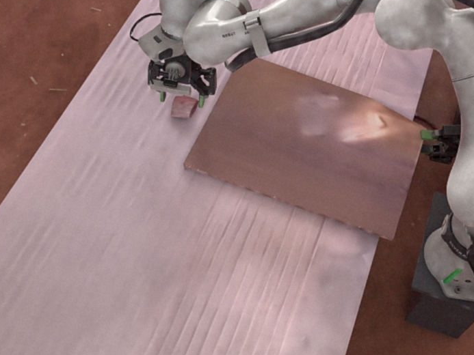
Along its longest axis, the brown wooden board at <271, 152> measures 0.48 m.
